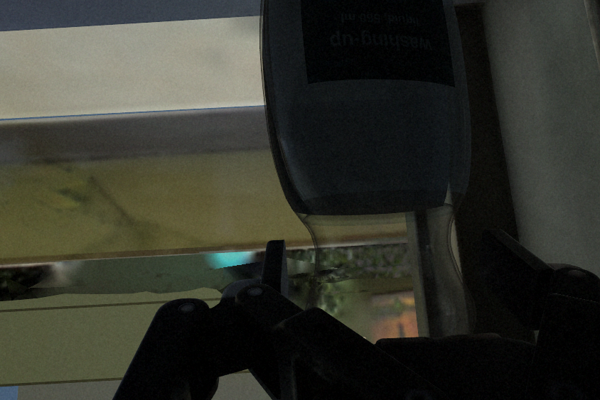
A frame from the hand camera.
Query: How far is point 20,3 from my fingertips?
Result: 23.2 centimetres
Query: How far is point 556,47 from my fingertips?
Result: 12.0 centimetres
Query: How far is point 394,10 from my fingertips?
Result: 9.5 centimetres
